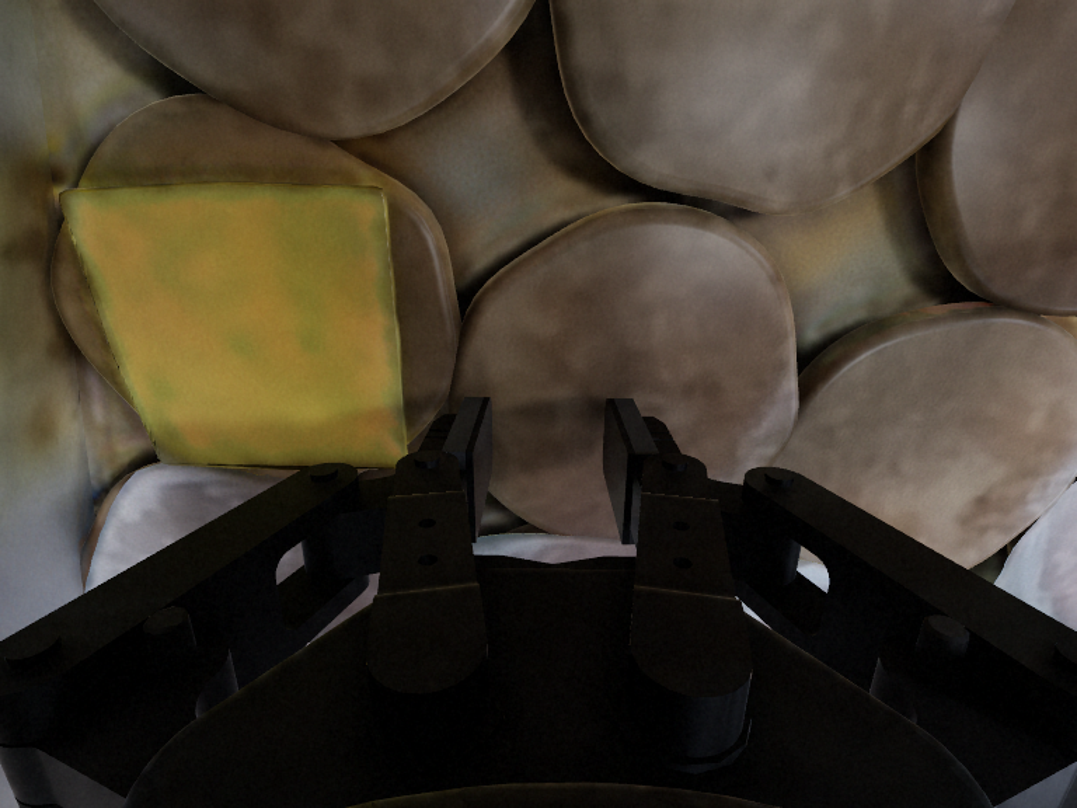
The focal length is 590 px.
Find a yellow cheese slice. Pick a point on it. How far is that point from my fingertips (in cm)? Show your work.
Where the fingertips would meet: at (548, 440), depth ≈ 15.4 cm
Yellow cheese slice: at (208, 291), depth ≈ 14.4 cm
Forward = object depth − fingertip depth = 14.4 − 15.4 = -1.0 cm
Right of the fingertips ≈ -8.3 cm
Down from the fingertips ≈ -3.7 cm
Distance = √(forward² + right² + down²) = √((-1.0)² + (-8.3)² + (-3.7)²) = 9.1 cm
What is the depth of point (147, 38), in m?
0.121
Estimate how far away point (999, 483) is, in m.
0.182
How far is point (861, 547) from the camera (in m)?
0.089
